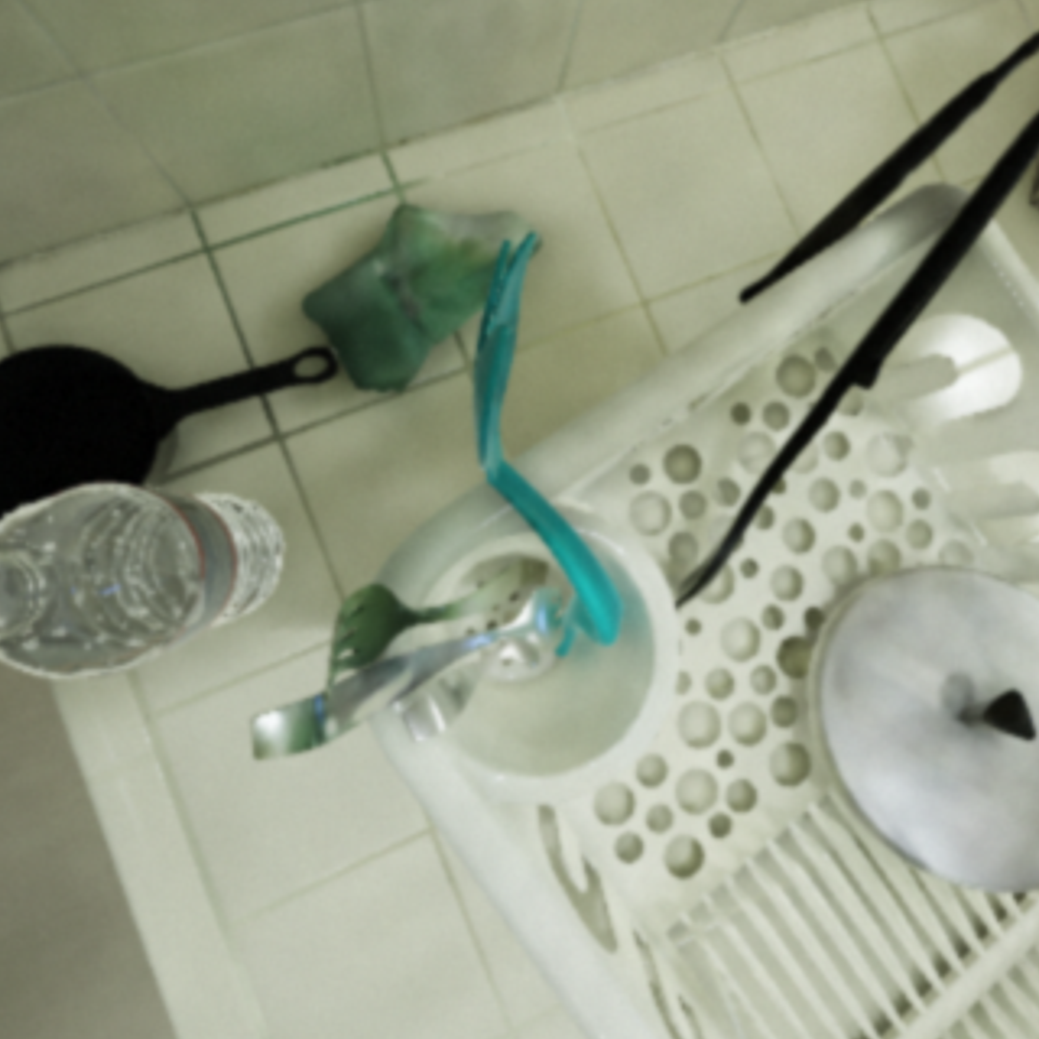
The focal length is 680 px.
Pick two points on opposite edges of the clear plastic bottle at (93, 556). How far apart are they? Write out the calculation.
Physical size ≈ 5.8 cm
Edges: (69, 490), (134, 668)
Apparent size = √((134 - 69)² + (668 - 490)²) = 189 px
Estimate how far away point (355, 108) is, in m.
0.348
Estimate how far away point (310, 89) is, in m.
0.321
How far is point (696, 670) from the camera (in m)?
0.370
